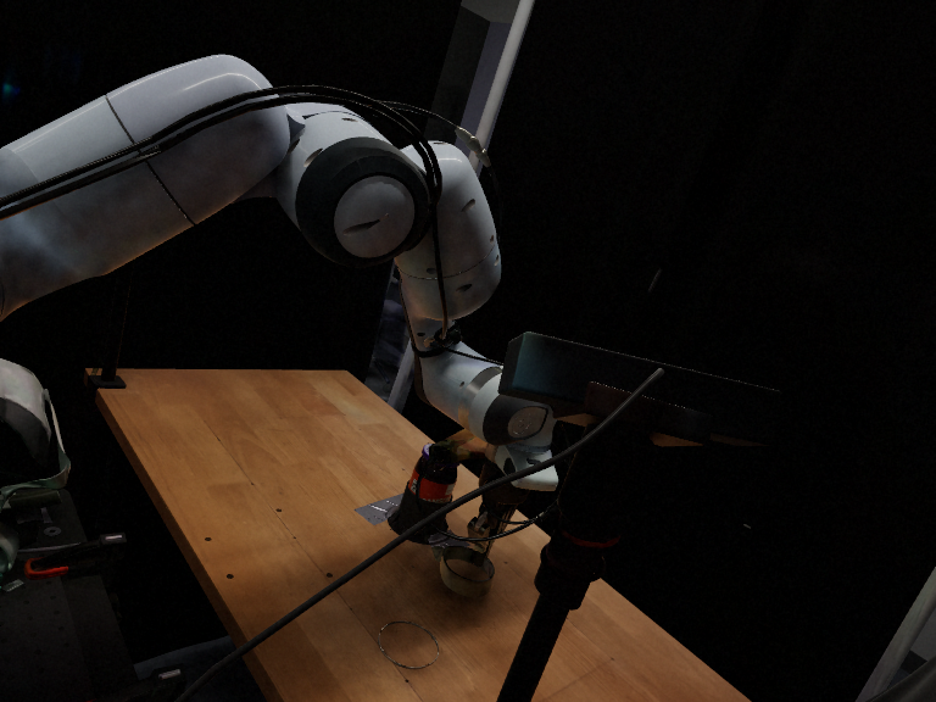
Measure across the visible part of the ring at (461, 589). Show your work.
Real span ≈ 8.4 cm
Edge pixels: (440, 571), (494, 571)
Span in the image = 494 − 440 = 54 px
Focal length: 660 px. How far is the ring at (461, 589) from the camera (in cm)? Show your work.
Distance = focal length × real span ÷ span in the image = 660 × 8.4 ÷ 54 = 102.7 cm
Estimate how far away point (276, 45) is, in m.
1.285
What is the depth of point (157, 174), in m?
0.471
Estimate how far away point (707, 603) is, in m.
1.257
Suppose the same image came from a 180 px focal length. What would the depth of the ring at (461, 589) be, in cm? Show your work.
Distance = focal length × real span ÷ span in the image = 180 × 8.4 ÷ 54 = 28.0 cm
